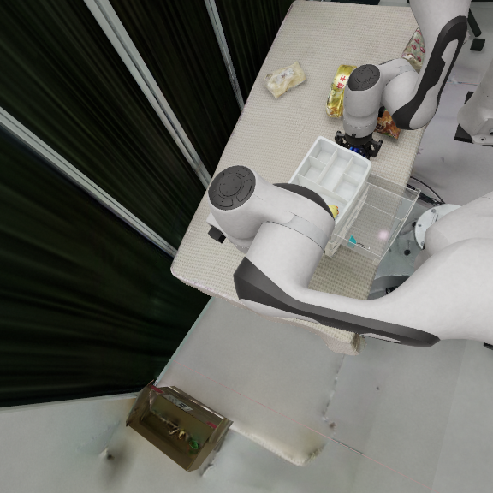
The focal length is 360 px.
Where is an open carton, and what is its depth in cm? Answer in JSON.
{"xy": [157, 403], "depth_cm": 163.3}
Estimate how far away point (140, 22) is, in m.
1.153
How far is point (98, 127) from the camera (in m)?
0.931
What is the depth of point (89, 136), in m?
0.888
